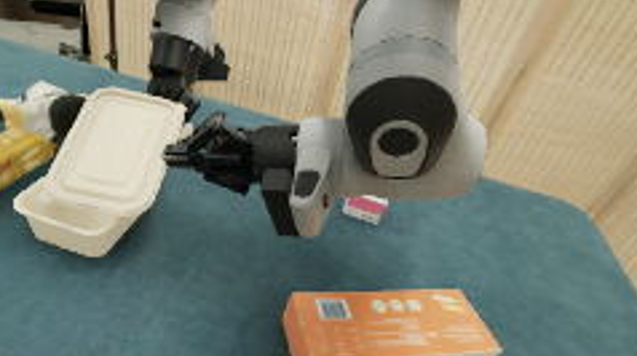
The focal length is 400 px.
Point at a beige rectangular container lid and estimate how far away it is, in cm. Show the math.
Position in the image: (116, 151)
Edges: (67, 137), (165, 172)
Apparent size = sqrt((165 - 67)**2 + (172 - 137)**2) = 104 px
True size ~ 13.0 cm
Distance from the camera = focal length * true size / apparent size = 400 * 13.0 / 104 = 50.0 cm
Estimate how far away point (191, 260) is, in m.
0.527
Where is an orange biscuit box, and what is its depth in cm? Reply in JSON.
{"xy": [389, 338], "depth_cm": 42.8}
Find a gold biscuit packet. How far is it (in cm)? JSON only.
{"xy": [12, 153], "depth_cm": 55.0}
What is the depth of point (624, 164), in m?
1.213
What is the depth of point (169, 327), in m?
0.446
